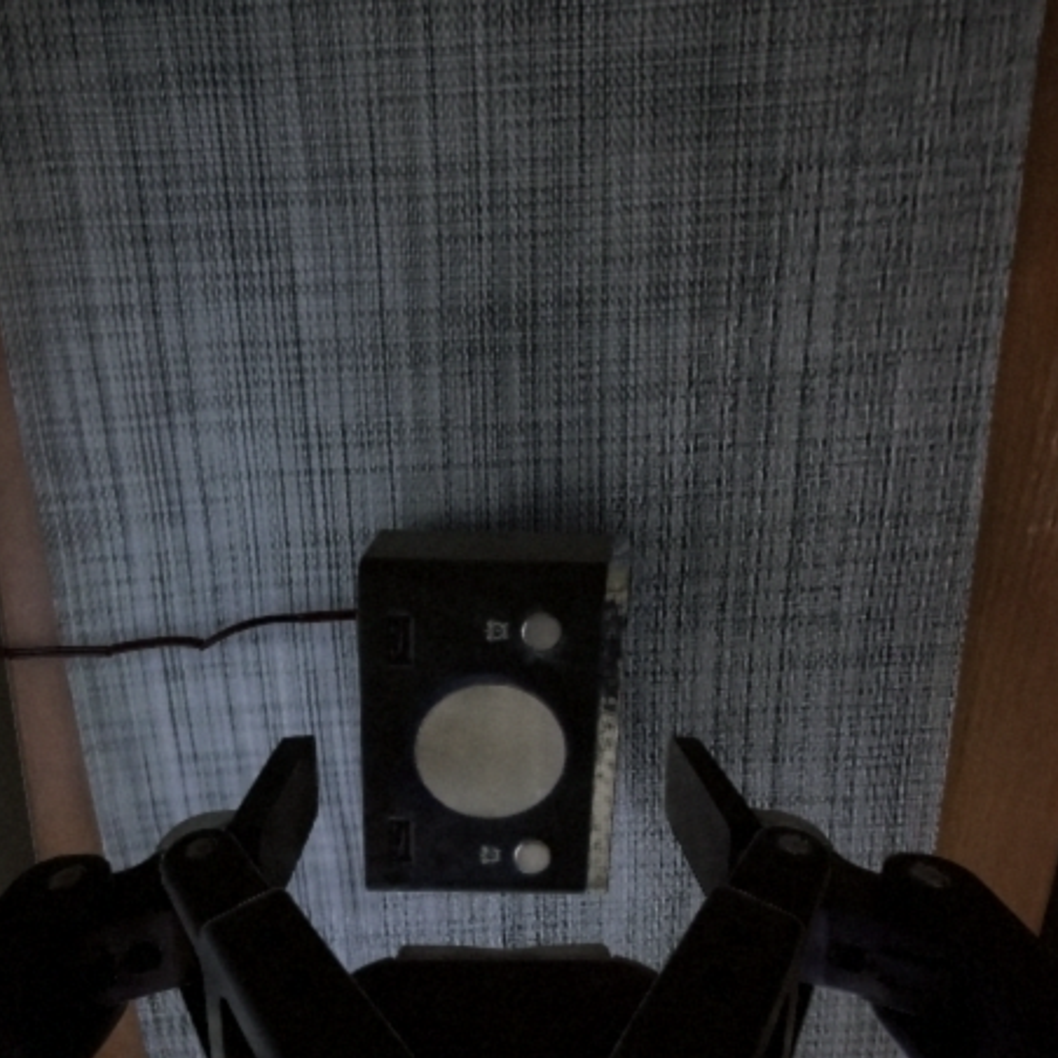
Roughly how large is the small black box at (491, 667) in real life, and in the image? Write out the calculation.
Physical size ≈ 10.3 cm
Endpoints: (487, 891), (494, 531)
Size in pixels = √((494 − 487)² + (891 − 531)²) = 360 px
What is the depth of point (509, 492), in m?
0.212
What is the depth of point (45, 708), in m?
0.230
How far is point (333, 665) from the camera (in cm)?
22.4
